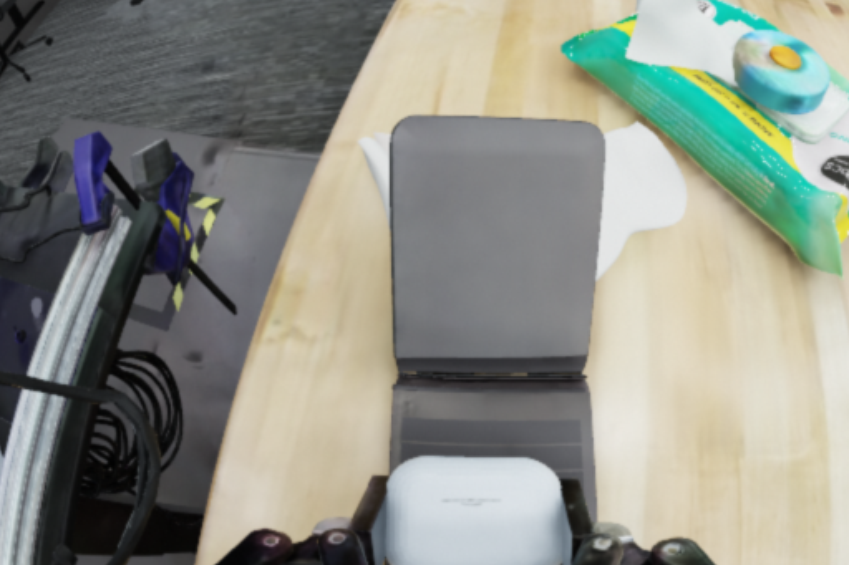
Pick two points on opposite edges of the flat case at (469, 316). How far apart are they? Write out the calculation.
Real size ≈ 9.1 cm
Edge pixels: (393, 315), (591, 319)
Size in the image = √((591 − 393)² + (319 − 315)²) = 198 px
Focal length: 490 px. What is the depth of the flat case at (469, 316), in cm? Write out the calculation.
Distance from the camera = focal length × real size ÷ size in the image = 490 × 9.1 ÷ 198 = 22.5 cm
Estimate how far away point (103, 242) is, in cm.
29.0
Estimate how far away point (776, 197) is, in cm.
25.0
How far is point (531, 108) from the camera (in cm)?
33.3
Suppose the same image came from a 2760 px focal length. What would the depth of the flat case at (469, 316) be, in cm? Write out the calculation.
Distance from the camera = focal length × real size ÷ size in the image = 2760 × 9.1 ÷ 198 = 126.8 cm
